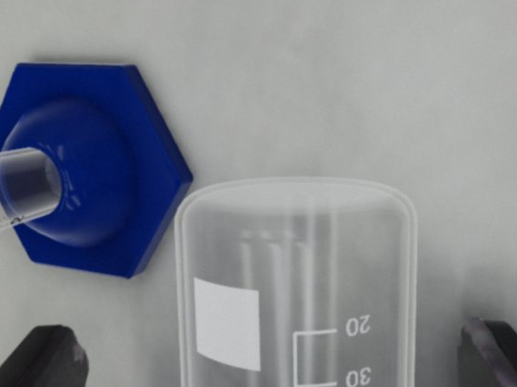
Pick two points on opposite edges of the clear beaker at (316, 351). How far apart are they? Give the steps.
True size ≈ 3.8 cm
Endpoints: (180, 351), (415, 351)
Size in pixels = 415 - 180 = 235 px
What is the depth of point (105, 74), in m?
0.115
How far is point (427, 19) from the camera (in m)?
0.098
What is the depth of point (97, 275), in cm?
13.5
